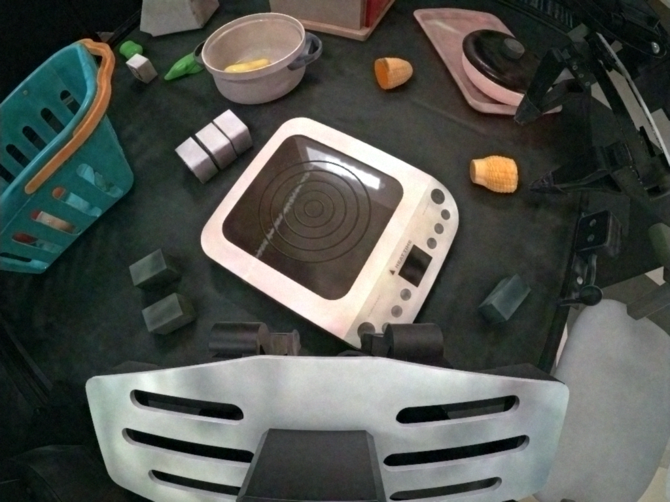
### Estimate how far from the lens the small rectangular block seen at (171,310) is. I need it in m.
Approximately 0.24 meters.

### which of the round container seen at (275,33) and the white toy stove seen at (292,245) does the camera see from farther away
Farther: the round container

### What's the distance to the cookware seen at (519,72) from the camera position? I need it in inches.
That's 11 inches.

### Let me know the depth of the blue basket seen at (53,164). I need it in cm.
18 centimeters from the camera.

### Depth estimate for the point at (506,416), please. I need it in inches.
It's about 3 inches away.

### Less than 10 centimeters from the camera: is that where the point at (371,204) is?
No

